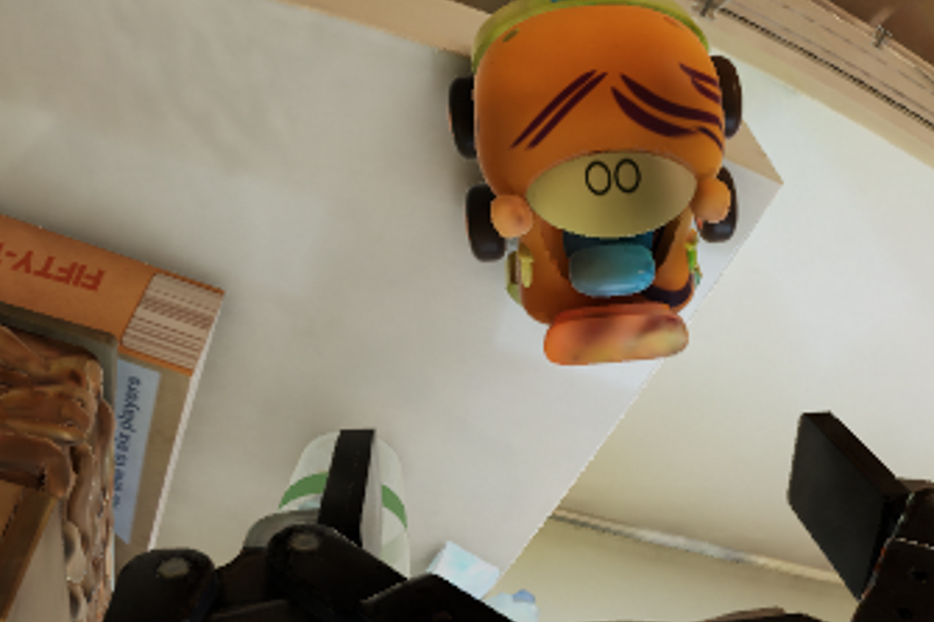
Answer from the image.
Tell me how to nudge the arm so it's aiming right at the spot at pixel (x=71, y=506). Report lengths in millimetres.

Left: 156 mm, then down: 59 mm

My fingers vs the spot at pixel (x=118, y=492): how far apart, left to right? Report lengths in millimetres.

Left: 177 mm

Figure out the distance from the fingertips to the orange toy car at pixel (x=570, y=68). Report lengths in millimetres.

111 mm

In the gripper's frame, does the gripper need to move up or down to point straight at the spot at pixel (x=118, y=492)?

Down

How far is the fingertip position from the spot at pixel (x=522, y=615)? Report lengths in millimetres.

352 mm

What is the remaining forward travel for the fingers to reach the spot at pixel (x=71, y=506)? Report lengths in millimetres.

68 mm

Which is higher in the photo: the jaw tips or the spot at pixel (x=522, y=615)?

The jaw tips

